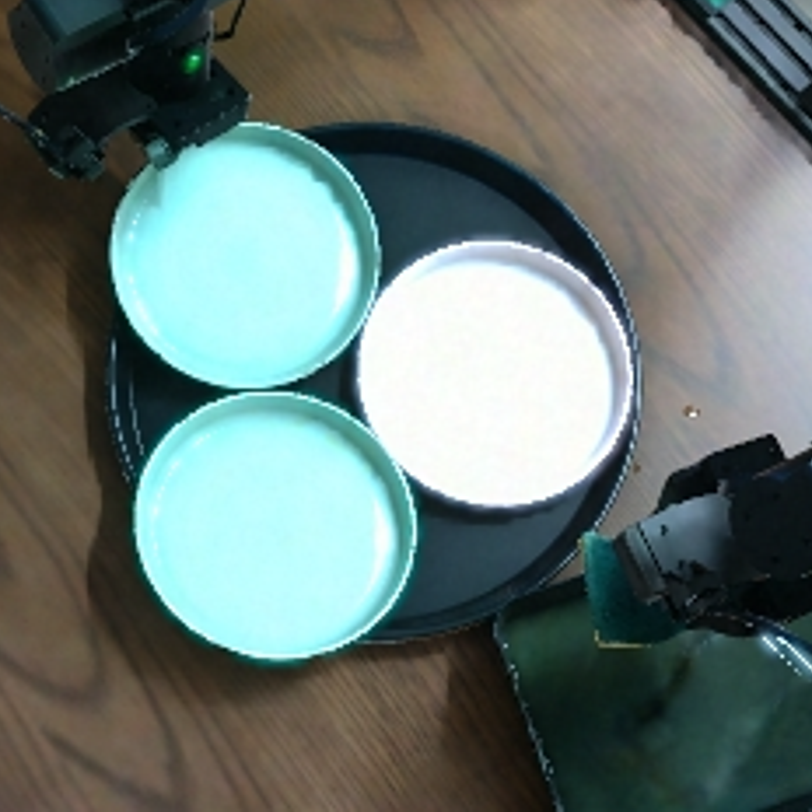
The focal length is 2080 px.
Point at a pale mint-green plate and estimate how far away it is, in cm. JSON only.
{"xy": [264, 481], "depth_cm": 138.9}
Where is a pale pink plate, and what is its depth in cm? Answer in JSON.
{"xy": [523, 327], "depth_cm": 143.5}
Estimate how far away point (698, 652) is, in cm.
136.3
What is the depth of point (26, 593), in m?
1.379
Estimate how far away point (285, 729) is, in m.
1.354
